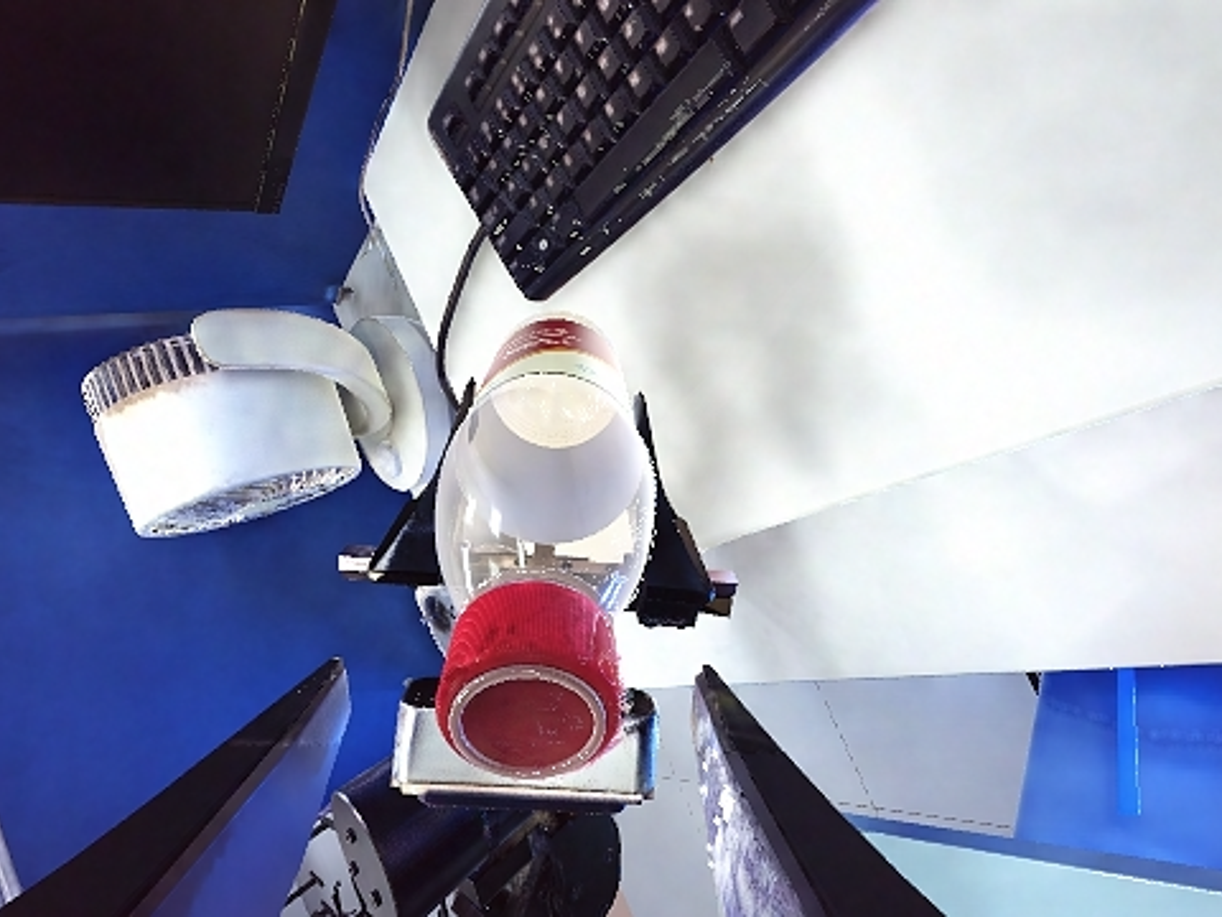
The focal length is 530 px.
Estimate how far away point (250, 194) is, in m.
0.333
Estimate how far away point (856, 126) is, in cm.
23.6
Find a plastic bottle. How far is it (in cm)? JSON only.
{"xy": [530, 441], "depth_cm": 12.6}
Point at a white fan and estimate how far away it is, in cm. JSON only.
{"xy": [227, 459], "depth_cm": 43.8}
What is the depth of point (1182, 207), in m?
0.179
